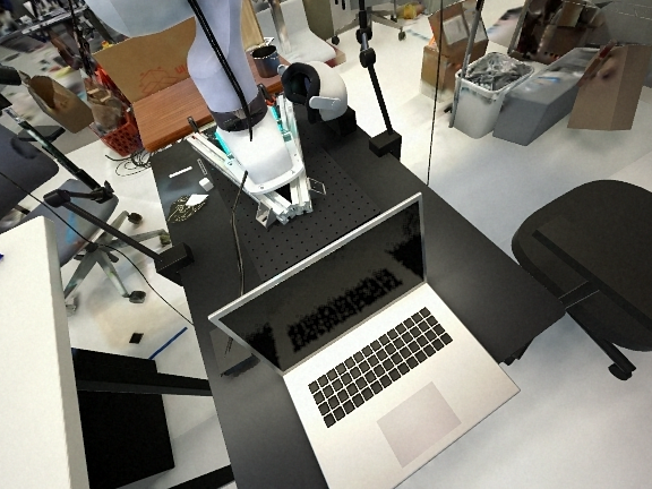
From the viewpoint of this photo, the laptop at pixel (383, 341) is 45cm away.
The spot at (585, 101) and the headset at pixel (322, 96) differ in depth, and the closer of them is the headset at pixel (322, 96).
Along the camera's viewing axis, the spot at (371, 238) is 35cm out.
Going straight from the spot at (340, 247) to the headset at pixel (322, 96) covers 46cm.
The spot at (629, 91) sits 121cm from the camera.
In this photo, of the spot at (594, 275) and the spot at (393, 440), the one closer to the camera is the spot at (393, 440).
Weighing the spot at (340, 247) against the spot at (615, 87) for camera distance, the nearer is the spot at (340, 247).
